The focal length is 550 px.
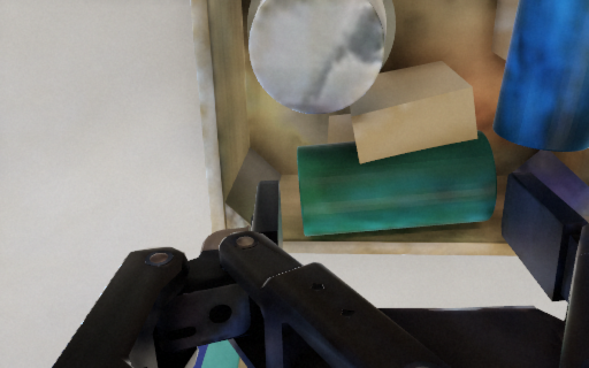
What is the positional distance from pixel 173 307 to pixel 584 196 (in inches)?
5.55

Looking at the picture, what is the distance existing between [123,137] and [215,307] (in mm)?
140

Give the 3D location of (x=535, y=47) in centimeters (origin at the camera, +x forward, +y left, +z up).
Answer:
(15.6, -6.9, 3.9)

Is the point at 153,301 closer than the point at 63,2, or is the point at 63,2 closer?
the point at 153,301

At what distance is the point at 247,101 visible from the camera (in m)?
0.225

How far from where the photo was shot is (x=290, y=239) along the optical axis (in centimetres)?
18.2

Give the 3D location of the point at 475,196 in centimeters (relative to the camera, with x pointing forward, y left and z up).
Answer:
(16.6, -5.5, -0.4)

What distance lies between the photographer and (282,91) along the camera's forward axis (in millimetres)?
150

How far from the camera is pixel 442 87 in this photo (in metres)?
0.171

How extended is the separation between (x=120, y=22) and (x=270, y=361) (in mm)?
163

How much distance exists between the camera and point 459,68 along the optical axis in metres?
0.213

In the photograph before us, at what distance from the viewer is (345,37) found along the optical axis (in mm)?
143

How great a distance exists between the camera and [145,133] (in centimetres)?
23.7

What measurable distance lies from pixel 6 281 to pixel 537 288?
0.844 ft

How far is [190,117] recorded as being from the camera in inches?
9.17

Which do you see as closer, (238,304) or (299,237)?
(238,304)

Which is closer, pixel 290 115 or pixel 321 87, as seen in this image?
pixel 321 87
